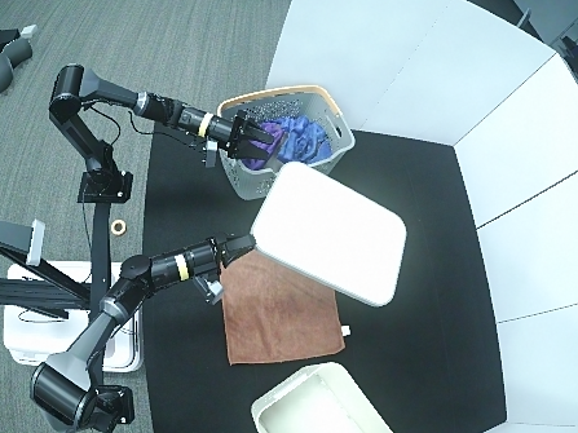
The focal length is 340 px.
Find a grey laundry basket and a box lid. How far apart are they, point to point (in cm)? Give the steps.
Grey laundry basket: at (313, 98), depth ≈ 106.0 cm
Box lid: at (292, 220), depth ≈ 71.7 cm
Gap in the image plane ≈ 41.9 cm
Depth gap = 106.0 − 71.7 = 34.3 cm
Straight-line distance = √(gap in the image plane² + depth gap²) = √(41.9² + 34.3²) = 54.1 cm
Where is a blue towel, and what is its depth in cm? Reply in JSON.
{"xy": [300, 149], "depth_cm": 103.5}
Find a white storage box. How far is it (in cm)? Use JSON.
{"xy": [309, 416], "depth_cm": 85.8}
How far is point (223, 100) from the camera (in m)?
2.00
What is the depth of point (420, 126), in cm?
129.2
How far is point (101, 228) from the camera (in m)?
0.82
